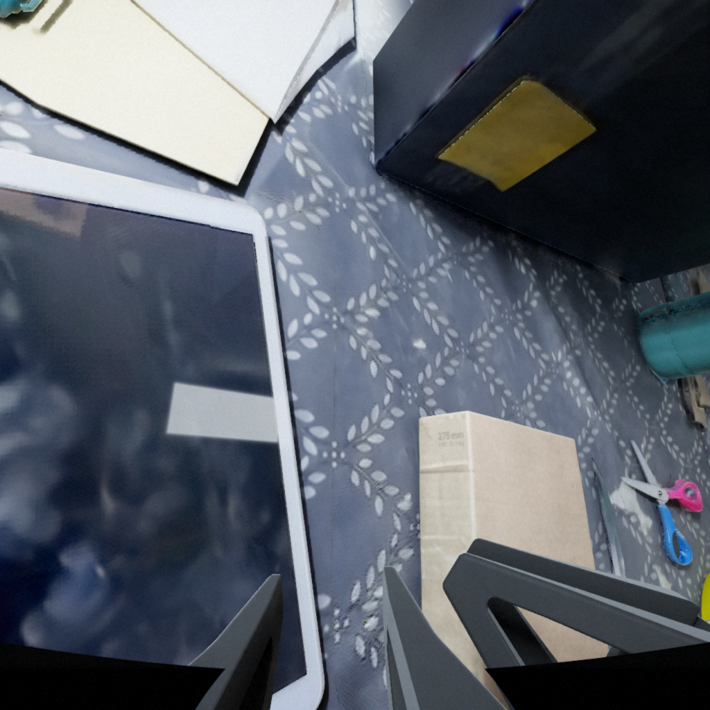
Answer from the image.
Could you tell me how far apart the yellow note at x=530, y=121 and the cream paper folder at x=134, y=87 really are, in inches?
9.1in

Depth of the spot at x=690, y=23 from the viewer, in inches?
8.0in

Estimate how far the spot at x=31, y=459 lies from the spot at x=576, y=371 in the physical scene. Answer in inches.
16.9in

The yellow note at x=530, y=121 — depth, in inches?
10.2in

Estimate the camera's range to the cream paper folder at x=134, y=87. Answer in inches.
8.0in

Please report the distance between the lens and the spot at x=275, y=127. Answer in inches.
10.2in

